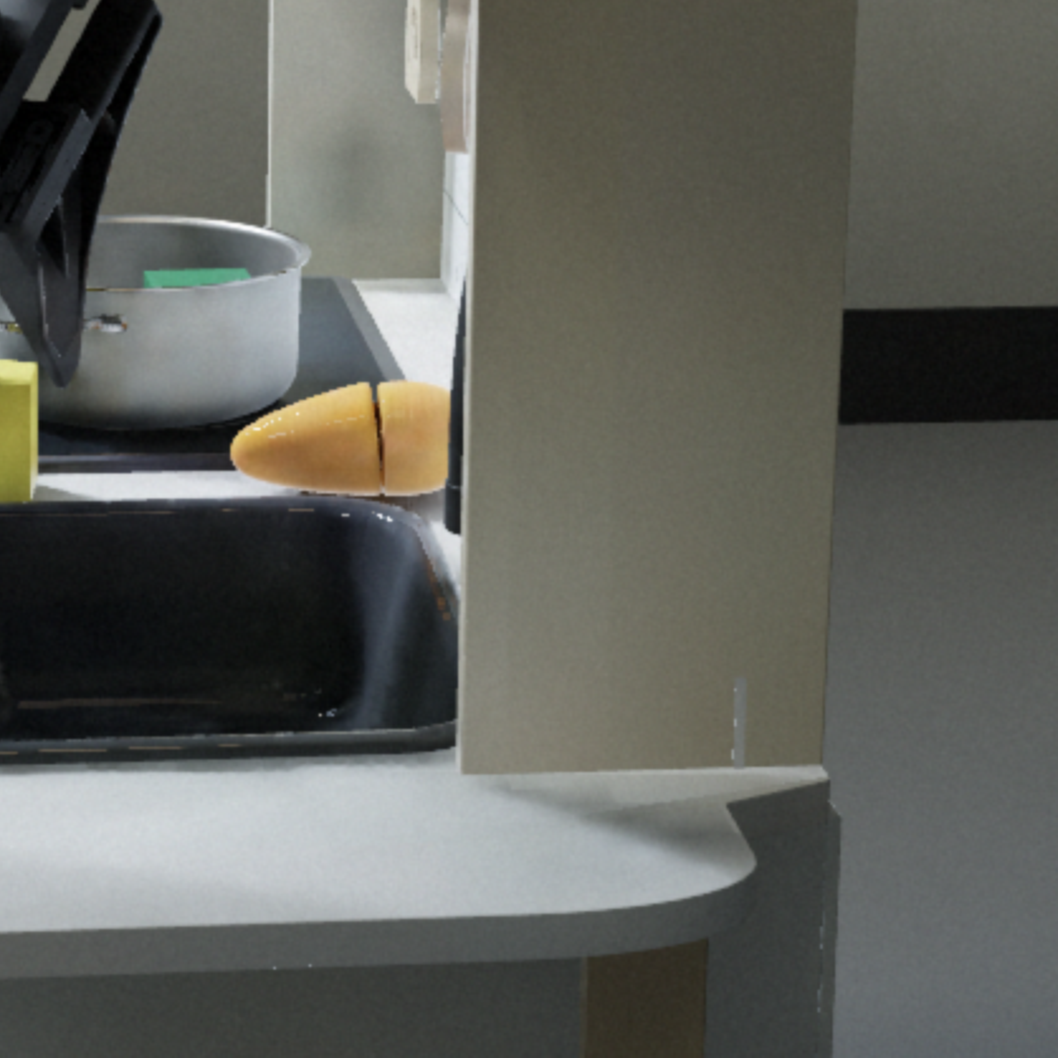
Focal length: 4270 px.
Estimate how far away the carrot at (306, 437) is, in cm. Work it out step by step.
True size: about 2.9 cm
Edge pixels: (306, 399), (306, 490)
Apparent size = 490 - 399 = 91 px
Depth = focal length * true size / apparent size = 4270 * 2.9 / 91 = 136.1 cm
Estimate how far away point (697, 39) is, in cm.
107.6
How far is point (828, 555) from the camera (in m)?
1.117
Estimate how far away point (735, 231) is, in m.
1.090
